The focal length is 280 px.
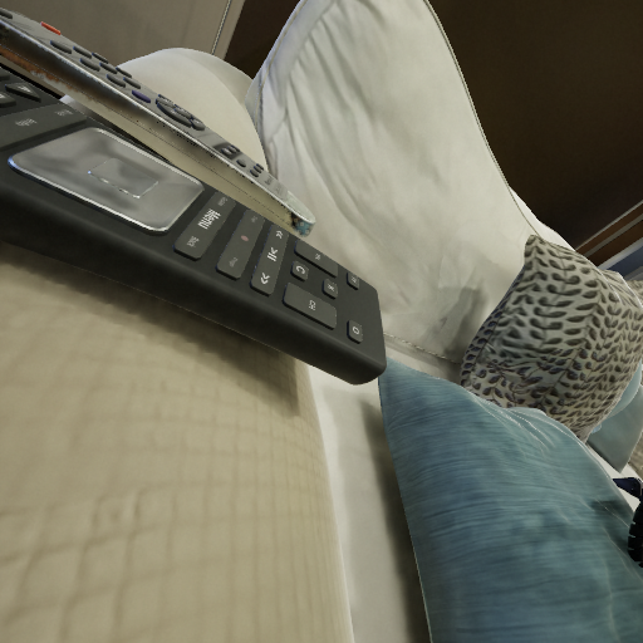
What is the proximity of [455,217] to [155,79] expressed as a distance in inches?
18.60

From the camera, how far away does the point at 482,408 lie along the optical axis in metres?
0.313

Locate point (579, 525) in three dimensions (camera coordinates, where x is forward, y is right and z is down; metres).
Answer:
(0.255, 0.235, 0.186)

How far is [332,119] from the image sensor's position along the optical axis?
0.377 metres

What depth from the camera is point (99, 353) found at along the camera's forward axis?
0.066 meters

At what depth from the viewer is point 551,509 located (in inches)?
10.14

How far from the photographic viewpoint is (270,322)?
0.079 meters

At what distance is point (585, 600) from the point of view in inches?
8.17

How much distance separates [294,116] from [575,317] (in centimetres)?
54.5

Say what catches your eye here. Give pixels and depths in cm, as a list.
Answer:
- black remote (53, 155): 6.7 cm

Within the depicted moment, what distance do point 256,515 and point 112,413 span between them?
0.042 m

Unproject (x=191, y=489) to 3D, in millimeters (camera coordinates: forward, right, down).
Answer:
(62, -29, 37)

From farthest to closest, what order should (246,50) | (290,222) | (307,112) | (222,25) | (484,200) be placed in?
(246,50) → (222,25) → (484,200) → (307,112) → (290,222)

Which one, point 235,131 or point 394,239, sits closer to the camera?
point 235,131

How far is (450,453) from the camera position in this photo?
0.280 meters

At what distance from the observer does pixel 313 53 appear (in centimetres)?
33.6

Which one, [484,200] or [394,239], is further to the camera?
[484,200]

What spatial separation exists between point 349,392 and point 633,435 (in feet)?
4.164
